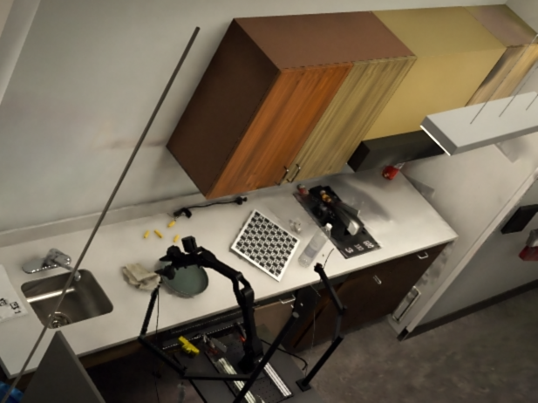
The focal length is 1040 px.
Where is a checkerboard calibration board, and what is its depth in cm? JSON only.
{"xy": [266, 236], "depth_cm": 545.5}
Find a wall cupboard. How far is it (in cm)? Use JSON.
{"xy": [252, 58], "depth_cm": 436.4}
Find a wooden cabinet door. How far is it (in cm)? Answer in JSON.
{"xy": [286, 107], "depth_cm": 448.9}
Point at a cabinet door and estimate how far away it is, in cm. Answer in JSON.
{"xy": [357, 108], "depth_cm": 489.3}
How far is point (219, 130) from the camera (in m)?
4.569
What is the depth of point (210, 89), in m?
4.577
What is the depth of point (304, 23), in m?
4.648
